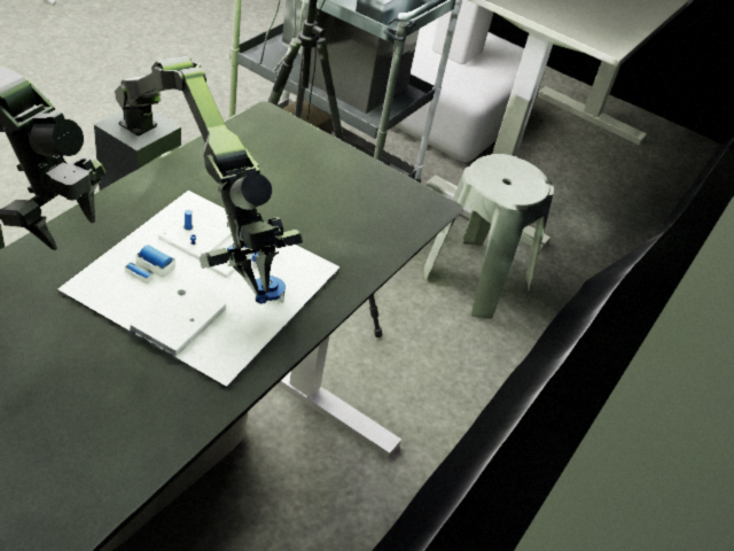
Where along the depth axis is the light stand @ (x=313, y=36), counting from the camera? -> Somewhere near 2.24m.
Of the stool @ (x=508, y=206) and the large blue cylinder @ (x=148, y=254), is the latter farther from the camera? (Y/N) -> N
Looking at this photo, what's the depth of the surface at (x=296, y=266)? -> 1.72m or so.
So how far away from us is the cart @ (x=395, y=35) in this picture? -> About 2.56m.
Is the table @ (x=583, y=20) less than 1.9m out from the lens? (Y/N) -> N
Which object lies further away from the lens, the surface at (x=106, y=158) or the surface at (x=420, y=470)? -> The surface at (x=420, y=470) is the farther one.
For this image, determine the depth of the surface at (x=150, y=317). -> Around 1.55m.
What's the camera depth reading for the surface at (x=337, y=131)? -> Its depth is about 2.38m.
